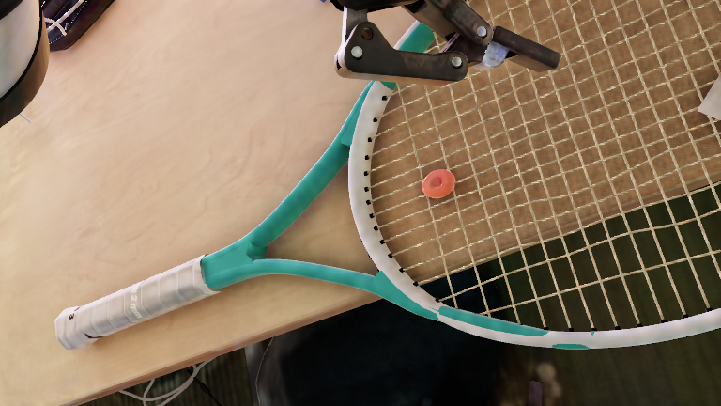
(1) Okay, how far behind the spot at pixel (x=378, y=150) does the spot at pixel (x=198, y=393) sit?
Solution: 42.1 in.
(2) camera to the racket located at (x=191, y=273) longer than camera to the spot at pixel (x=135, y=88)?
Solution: No.
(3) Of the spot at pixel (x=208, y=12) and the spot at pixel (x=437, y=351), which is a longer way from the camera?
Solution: The spot at pixel (x=437, y=351).
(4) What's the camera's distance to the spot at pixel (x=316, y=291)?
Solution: 20.6 in.
